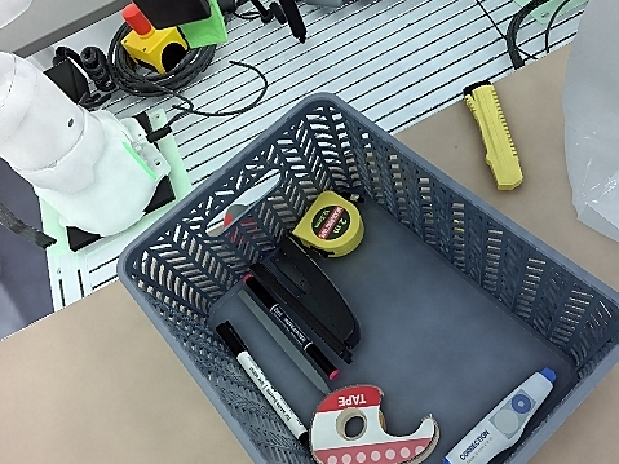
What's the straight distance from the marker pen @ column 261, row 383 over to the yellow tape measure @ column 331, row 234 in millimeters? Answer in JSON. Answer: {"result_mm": 147}
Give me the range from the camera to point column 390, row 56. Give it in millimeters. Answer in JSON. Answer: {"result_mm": 781}
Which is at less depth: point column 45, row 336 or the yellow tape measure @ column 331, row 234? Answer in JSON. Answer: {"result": "yellow tape measure @ column 331, row 234"}
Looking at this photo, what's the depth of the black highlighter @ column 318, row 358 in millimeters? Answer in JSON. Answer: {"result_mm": 417}
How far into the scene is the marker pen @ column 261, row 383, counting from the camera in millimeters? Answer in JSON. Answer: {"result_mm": 418}
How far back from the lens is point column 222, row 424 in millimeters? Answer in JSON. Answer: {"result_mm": 427}
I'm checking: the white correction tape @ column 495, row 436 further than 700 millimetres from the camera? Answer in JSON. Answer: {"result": false}
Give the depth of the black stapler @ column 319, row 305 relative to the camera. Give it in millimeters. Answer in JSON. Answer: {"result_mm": 422}
